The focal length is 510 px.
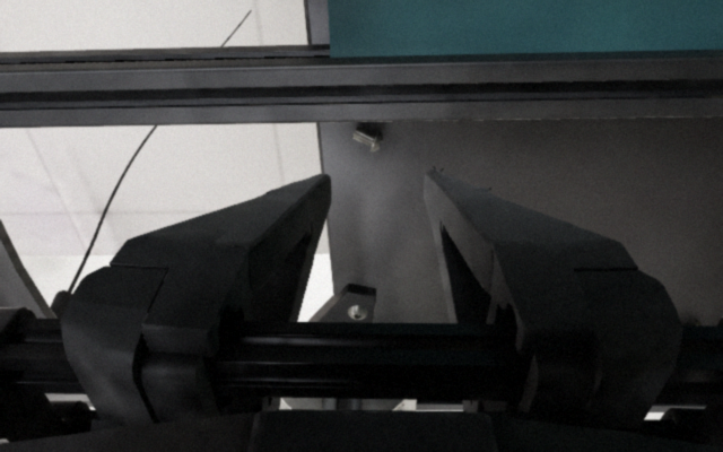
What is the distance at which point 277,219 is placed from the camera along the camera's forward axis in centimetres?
11.4

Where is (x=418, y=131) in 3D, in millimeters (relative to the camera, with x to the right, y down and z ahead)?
(22, -36, 194)

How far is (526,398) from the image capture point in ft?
0.290

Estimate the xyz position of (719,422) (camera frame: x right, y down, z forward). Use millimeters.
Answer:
(66, 36, 96)

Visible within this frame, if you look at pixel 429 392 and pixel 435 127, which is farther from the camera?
pixel 435 127

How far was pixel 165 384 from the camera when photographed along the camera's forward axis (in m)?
0.083

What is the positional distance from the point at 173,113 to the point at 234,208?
0.214 feet

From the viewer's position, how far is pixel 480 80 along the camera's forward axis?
160mm

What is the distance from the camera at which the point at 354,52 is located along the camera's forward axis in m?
0.166

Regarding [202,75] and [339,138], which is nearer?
[202,75]

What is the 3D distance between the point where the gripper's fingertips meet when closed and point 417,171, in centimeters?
4.4

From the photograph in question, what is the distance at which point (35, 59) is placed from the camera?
0.568 ft

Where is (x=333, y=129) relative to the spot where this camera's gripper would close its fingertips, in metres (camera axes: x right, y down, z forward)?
(-0.016, -0.024, 0.028)

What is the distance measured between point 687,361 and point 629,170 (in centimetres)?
13.4

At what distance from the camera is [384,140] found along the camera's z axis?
197mm

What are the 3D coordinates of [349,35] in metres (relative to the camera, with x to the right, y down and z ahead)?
(-0.004, -0.061, 0.165)

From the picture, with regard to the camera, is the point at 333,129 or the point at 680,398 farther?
the point at 333,129

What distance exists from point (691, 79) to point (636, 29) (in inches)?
0.97

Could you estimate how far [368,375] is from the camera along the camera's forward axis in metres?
0.089

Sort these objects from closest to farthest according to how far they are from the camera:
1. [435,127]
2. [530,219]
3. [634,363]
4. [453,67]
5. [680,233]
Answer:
[634,363] < [530,219] < [453,67] < [435,127] < [680,233]

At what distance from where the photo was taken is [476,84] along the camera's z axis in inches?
6.59

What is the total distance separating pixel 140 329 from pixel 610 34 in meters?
0.158

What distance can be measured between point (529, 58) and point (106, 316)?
0.136 meters

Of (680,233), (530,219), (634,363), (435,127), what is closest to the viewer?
(634,363)

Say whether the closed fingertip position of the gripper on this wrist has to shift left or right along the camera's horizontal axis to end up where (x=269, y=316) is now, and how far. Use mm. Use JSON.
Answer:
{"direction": "left", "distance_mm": 29}

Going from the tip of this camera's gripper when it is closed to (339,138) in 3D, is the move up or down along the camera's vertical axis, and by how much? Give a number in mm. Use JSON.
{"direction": "up", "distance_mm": 21}

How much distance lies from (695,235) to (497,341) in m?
0.176
